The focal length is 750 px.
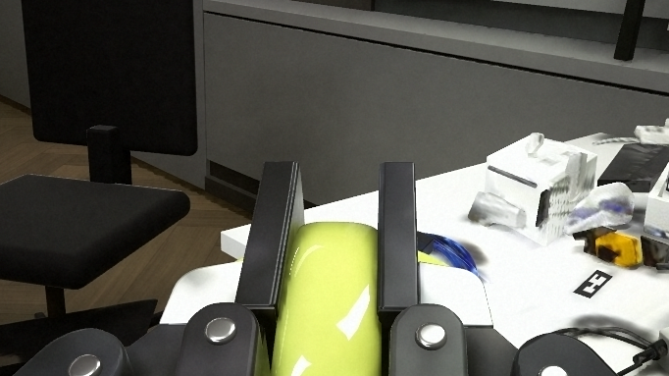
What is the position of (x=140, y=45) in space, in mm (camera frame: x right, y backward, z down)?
(-429, -1693, -317)

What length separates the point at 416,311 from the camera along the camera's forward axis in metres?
0.11

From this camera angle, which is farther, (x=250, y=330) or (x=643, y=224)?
(x=643, y=224)

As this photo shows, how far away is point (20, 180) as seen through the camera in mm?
1782

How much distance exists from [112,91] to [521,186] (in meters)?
1.18

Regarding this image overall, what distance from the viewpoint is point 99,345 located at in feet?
0.37

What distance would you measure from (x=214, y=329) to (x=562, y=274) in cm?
67.8

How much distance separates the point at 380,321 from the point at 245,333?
2.2cm

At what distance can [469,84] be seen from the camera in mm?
2028

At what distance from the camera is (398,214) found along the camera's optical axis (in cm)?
13.5

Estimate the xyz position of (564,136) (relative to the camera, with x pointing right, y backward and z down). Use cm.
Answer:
(57.4, -183.1, -12.7)

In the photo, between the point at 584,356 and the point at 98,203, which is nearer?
the point at 584,356

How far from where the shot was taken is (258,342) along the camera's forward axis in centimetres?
11.4

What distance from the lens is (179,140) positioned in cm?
173.6

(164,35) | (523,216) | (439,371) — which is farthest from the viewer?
(164,35)

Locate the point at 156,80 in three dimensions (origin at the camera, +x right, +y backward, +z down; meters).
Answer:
(-0.398, -1.707, -0.241)

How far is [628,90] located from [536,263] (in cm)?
106.9

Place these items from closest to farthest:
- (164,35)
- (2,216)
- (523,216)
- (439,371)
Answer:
1. (439,371)
2. (523,216)
3. (2,216)
4. (164,35)

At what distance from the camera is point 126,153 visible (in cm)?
180.9

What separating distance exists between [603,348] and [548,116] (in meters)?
1.33

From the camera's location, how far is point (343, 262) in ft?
0.42

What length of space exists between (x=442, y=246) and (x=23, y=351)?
1063mm

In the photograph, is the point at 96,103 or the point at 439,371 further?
the point at 96,103
